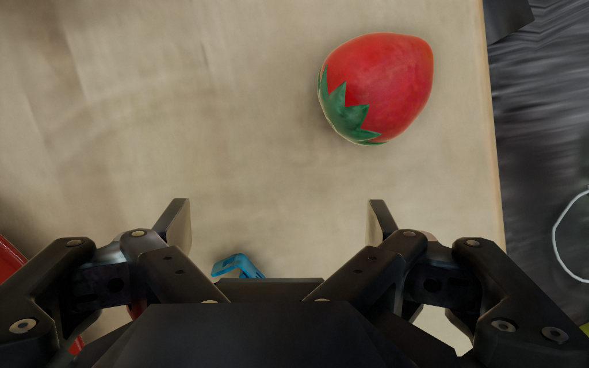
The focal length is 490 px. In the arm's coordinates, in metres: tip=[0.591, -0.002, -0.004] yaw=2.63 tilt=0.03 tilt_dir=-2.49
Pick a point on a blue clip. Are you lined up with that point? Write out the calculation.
Blue clip: at (247, 271)
Spot straight below the gripper: (280, 194)
Error right in the image ~ -0.016 m
Error up in the image ~ -0.034 m
Image right, in the arm's axes = (cos(yaw), sin(yaw)) = (cos(2.63), sin(2.63)) = (-0.872, 0.490)
Image up, in the arm's axes = (-sin(yaw), cos(yaw)) = (-0.490, -0.872)
Move = error right * image right + error up * image up = -0.016 * (-0.872, 0.490) + (-0.034) * (-0.490, -0.872) = (0.031, 0.022) m
Target = tip + move = (0.591, -0.002) + (0.031, 0.022) = (0.622, 0.020) m
Distance to move = sqrt(0.031**2 + 0.022**2) = 0.038 m
Lined up (within 0.02 m)? 0.038 >= 0.02, so no
